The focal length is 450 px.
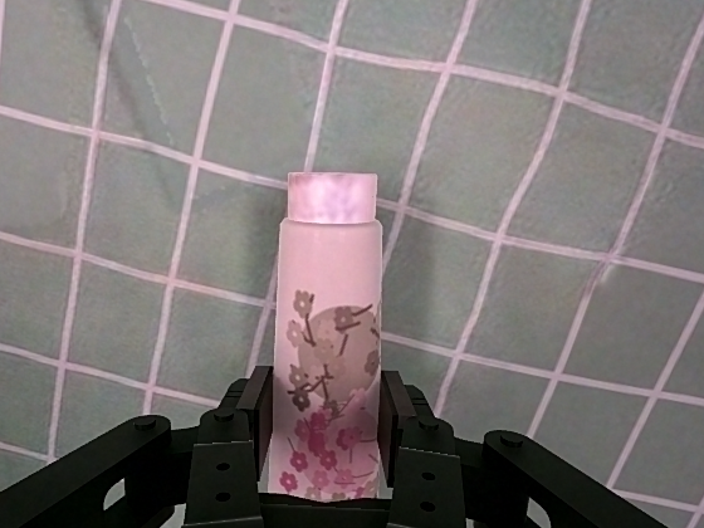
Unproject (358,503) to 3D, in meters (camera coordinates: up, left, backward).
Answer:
(-0.046, -0.001, -0.083)

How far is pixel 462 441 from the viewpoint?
4.55 inches

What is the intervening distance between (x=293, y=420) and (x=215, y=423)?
39 mm

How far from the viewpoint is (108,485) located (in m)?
0.084

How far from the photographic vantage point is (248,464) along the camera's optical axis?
0.081 meters

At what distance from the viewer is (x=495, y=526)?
0.105 m

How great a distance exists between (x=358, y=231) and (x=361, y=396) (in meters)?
0.052

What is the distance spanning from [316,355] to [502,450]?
56 millimetres

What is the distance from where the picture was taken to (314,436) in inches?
5.53

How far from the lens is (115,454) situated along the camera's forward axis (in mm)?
89

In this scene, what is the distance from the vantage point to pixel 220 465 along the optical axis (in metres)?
0.081

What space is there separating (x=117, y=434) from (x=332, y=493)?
7.9cm

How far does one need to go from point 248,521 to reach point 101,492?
0.133 feet

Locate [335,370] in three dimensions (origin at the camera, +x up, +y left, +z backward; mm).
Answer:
(-32, 6, -134)

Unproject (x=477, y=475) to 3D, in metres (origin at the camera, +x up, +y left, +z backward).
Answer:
(-0.049, -0.028, -0.105)

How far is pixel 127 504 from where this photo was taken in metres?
0.100

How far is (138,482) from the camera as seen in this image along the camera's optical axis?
0.320ft

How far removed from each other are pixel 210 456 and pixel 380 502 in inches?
1.34
